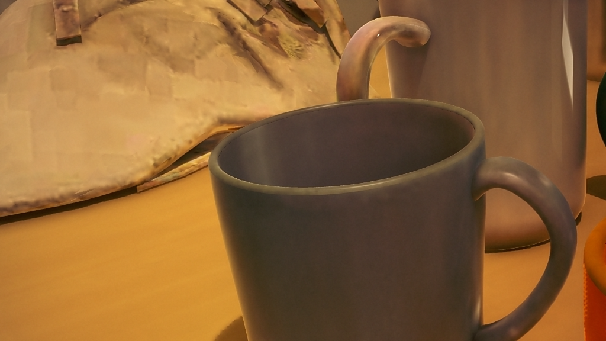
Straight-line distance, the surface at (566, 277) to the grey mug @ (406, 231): 5.3 cm.
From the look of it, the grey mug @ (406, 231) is 26.9 cm from the camera.
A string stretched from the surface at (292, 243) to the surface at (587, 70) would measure 42.8 cm.
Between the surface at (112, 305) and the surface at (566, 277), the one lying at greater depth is the surface at (112, 305).
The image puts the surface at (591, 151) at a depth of 51.5 cm.
